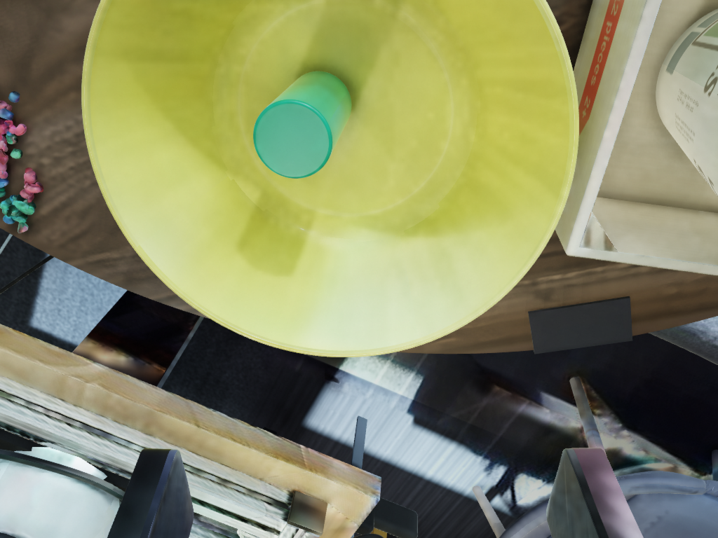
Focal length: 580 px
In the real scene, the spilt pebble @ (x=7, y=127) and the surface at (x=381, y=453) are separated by 1699mm, point to point.
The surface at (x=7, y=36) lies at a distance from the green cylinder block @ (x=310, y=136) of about 167mm.
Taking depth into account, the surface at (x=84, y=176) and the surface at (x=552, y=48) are 231mm apart.
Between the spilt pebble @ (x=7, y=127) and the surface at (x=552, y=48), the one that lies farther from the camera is the spilt pebble @ (x=7, y=127).
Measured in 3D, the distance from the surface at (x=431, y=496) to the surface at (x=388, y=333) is 1820mm.
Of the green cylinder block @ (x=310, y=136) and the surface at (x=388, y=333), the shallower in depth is the green cylinder block @ (x=310, y=136).
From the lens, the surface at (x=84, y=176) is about 294mm away.
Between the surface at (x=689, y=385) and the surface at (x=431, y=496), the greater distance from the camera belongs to the surface at (x=431, y=496).
